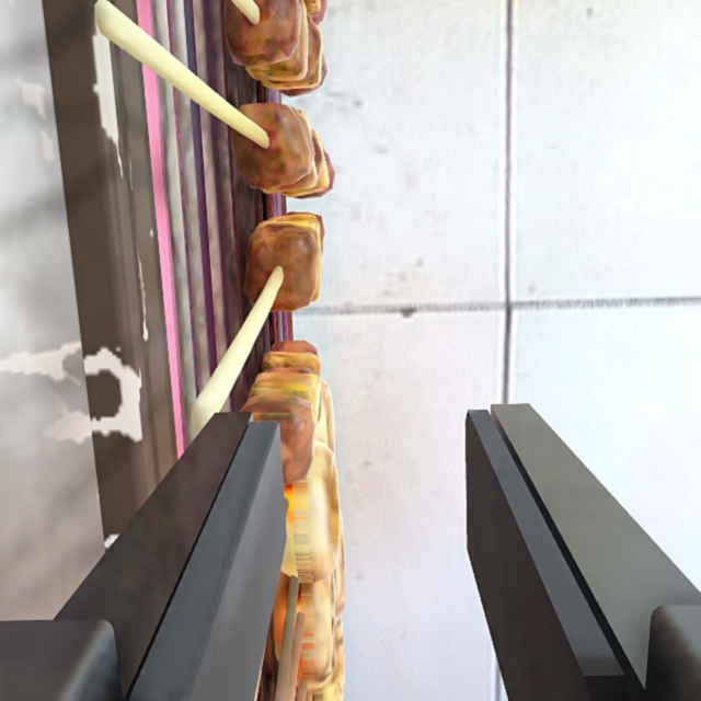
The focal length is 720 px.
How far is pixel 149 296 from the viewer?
158 mm

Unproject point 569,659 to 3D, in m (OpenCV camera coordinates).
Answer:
(0.012, 0.016, 0.038)

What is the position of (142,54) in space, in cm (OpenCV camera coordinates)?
(-3.0, -4.3, 10.4)

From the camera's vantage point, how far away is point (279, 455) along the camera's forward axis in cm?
7.5

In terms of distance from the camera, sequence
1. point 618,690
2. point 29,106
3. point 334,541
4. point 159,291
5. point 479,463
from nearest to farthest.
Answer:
point 618,690, point 479,463, point 29,106, point 159,291, point 334,541

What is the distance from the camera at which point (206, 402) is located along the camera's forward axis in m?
0.092

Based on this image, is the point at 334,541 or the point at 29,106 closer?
the point at 29,106

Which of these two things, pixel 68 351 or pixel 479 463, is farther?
pixel 68 351

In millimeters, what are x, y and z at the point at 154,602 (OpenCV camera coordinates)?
(-12, 15, 43)

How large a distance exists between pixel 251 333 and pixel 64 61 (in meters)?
0.062

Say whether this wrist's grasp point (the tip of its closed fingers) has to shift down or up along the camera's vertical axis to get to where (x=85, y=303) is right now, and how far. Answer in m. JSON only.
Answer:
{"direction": "up", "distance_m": 0.023}

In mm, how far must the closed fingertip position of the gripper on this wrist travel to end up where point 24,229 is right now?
91

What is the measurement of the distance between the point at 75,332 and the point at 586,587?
4.78 inches

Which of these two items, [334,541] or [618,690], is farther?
[334,541]

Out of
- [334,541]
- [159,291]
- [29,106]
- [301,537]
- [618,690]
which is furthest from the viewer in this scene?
[334,541]

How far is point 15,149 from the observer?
0.426 ft

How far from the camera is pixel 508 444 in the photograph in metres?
0.067

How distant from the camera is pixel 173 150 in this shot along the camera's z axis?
14.1cm

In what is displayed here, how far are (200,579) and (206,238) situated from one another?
0.331 meters

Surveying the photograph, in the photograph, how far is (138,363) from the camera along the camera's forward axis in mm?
149

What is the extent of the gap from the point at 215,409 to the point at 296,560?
12.7cm

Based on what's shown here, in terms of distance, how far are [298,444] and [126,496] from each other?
0.148 feet

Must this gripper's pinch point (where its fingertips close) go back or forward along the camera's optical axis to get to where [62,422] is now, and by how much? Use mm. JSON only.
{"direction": "forward", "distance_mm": 64}

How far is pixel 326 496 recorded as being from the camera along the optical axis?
0.696ft

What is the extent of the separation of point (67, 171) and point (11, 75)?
0.019m

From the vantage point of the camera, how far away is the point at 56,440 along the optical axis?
14.1 cm

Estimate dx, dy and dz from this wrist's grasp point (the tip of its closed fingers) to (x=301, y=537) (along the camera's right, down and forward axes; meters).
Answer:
(-0.017, 0.040, 0.130)
